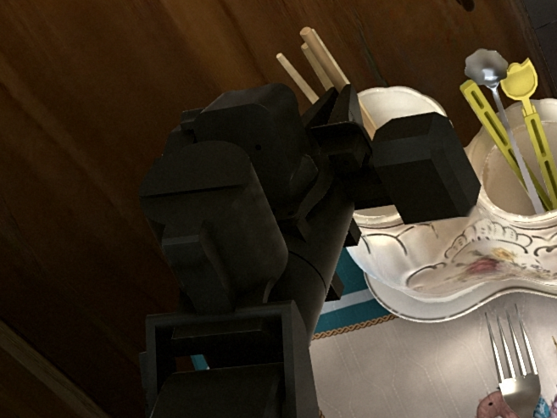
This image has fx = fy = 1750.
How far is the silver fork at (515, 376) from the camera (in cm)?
113.8
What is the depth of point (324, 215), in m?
0.93
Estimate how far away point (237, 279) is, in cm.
84.5
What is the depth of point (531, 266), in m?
1.09
